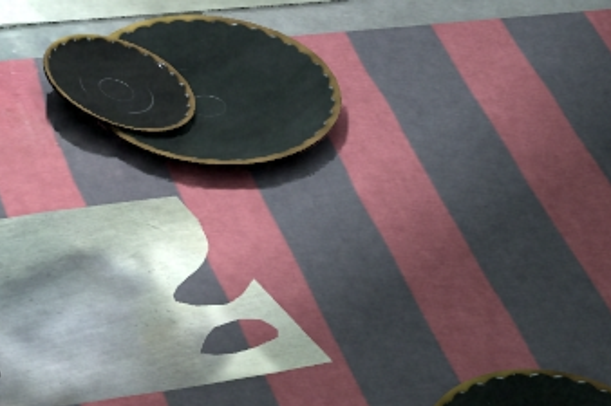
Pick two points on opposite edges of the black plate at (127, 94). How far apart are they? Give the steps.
Physical size: about 20.9 cm
Edges: (45, 52), (191, 115)
Apparent size = sqrt((191 - 45)^2 + (115 - 52)^2) = 159 px
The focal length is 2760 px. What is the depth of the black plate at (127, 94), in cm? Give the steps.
Distance from the camera = focal length * physical size / apparent size = 2760 * 20.9 / 159 = 362.8 cm
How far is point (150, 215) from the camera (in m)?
3.470
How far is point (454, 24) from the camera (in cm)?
383.7
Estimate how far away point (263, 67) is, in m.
3.707
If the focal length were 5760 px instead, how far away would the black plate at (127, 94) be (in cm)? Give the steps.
Distance from the camera = focal length * physical size / apparent size = 5760 * 20.9 / 159 = 757.1 cm
